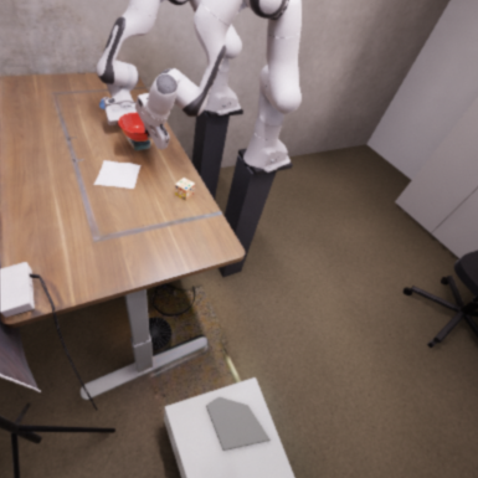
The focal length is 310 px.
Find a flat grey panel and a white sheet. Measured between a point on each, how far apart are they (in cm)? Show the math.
Flat grey panel: at (232, 425), depth ≈ 122.5 cm
White sheet: at (111, 170), depth ≈ 125.5 cm
Difference across the image ≈ 113.7 cm
Depth difference = 125.5 - 122.5 = 3.0 cm
Distance = √(difference across the image² + depth difference²) = √(113.7² + 3.0²) = 113.7 cm
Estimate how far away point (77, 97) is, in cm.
159.3
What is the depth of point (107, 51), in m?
1.250
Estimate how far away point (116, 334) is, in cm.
169.3
